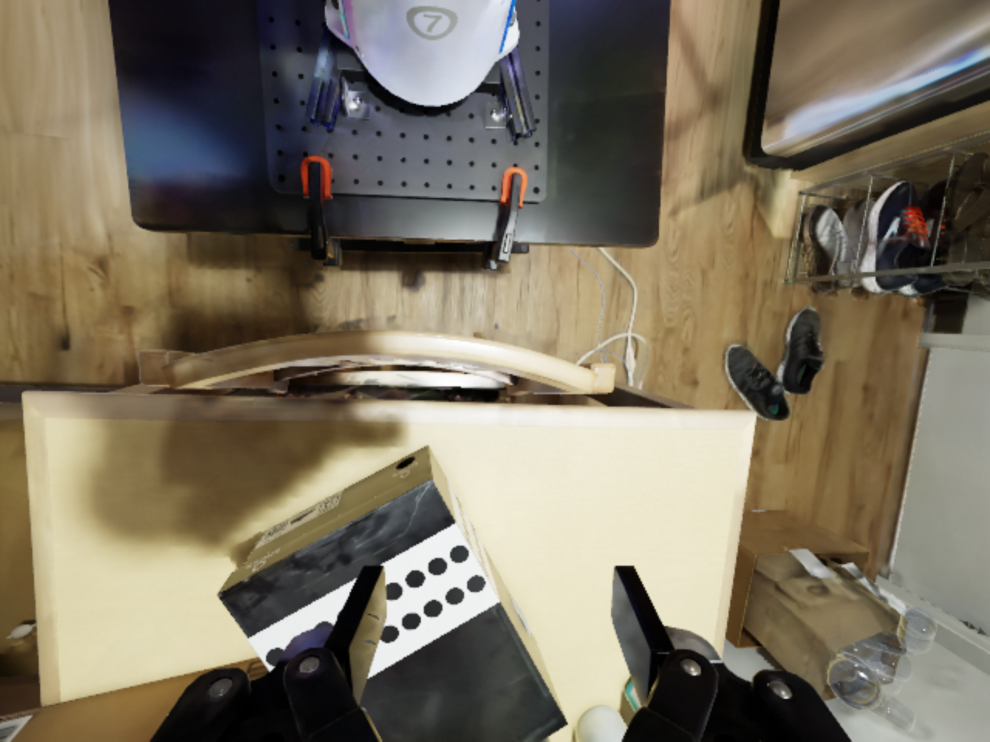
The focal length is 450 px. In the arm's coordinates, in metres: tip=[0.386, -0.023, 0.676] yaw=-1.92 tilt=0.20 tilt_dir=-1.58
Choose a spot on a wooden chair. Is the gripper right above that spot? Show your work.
Wooden chair: pixel (232, 371)
Where the gripper would land: (428, 365)
Offset right in the image ≈ -0.193 m
Offset up in the image ≈ 0.039 m
Image right, in the arm's axes = (cos(yaw), sin(yaw)) = (cos(-1.92), sin(-1.92)) = (-0.342, -0.940)
Image up, in the arm's axes = (-sin(yaw), cos(yaw)) = (0.940, -0.342)
Move = offset right * image right + offset up * image up = -0.193 * (-0.342, -0.940) + 0.039 * (0.940, -0.342) = (0.103, 0.168) m
Goal = tip + move = (0.386, -0.023) + (0.103, 0.168) = (0.489, 0.145) m
Distance to move = sqrt(0.103^2 + 0.168^2) = 0.197 m
Lined up (within 0.02 m)? 0.197 >= 0.02, so no
